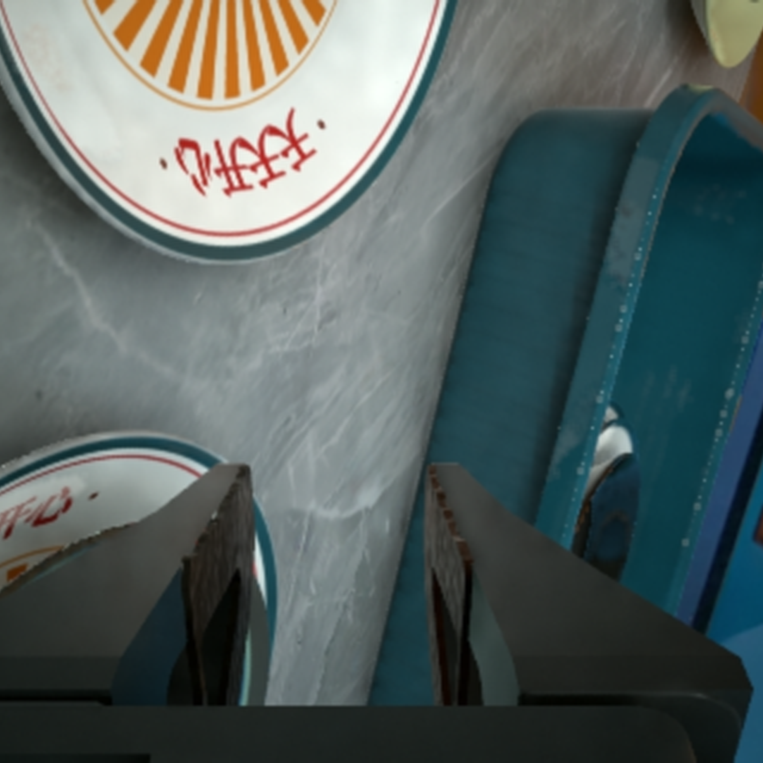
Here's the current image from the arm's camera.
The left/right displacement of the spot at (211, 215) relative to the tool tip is 3 centimeters to the left.
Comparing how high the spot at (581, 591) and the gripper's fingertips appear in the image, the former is lower.
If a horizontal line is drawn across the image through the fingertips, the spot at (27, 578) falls below it.
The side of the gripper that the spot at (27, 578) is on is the left.
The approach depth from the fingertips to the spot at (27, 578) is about 3 centimeters.
